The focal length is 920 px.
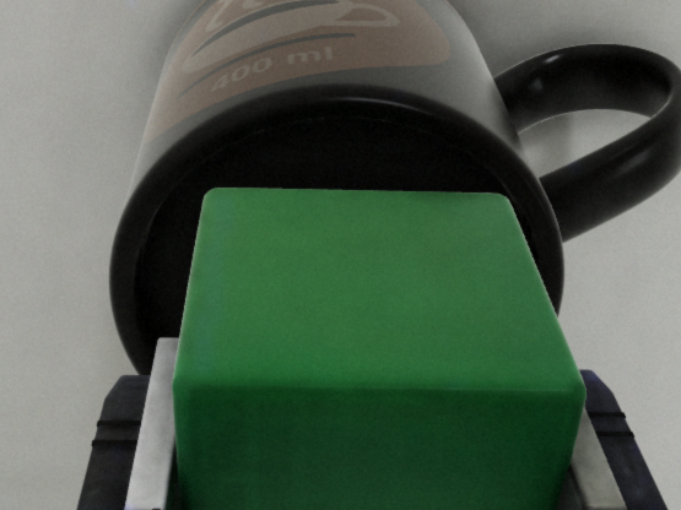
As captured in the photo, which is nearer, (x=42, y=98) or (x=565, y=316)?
(x=42, y=98)

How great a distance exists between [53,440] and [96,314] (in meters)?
0.057

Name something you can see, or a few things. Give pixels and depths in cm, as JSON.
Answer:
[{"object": "green cube", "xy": [434, 456], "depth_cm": 11.4}]

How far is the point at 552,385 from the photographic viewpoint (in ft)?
0.359

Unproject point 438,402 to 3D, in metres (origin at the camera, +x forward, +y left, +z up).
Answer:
(0.109, -0.012, -0.017)

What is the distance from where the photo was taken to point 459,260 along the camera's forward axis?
13.1cm

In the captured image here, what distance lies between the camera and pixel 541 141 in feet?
0.848

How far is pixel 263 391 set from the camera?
10.7 cm

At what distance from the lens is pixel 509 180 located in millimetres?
161

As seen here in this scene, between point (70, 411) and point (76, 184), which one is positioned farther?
point (70, 411)

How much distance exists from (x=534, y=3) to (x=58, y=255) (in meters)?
0.153

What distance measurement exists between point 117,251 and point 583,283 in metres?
0.166

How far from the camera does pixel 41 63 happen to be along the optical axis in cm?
24.0

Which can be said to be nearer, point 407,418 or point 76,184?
point 407,418

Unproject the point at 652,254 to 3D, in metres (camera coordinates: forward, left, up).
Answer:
(0.280, -0.094, 0.000)

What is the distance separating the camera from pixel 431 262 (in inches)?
5.14

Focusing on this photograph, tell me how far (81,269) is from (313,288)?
16.7cm

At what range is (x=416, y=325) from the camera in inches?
4.64
